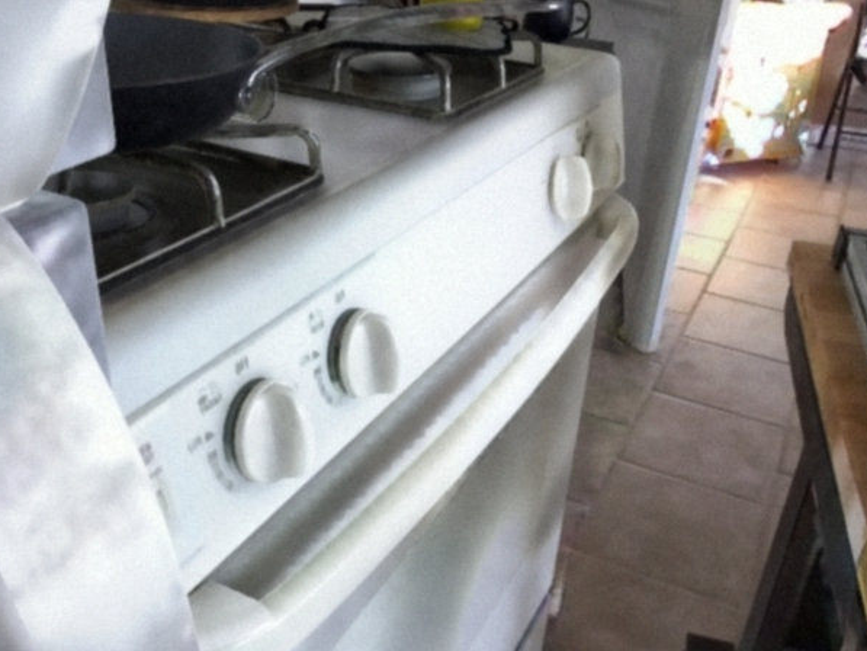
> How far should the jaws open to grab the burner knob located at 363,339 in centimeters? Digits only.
4.3
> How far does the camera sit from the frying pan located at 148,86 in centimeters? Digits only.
44.5
